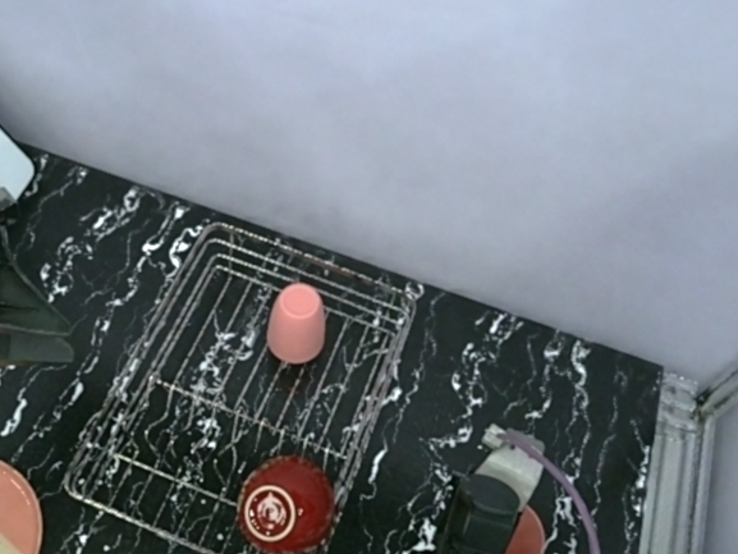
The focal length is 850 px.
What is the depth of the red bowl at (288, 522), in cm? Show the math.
Physical size ~ 11.3 cm
Edges: (237, 506), (334, 506)
Size in pixels = 334 - 237 = 97 px
Depth = focal length * physical size / size in pixels = 850 * 11.3 / 97 = 99.0 cm
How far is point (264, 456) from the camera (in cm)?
110.7
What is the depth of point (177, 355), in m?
1.171
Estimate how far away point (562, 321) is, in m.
1.279
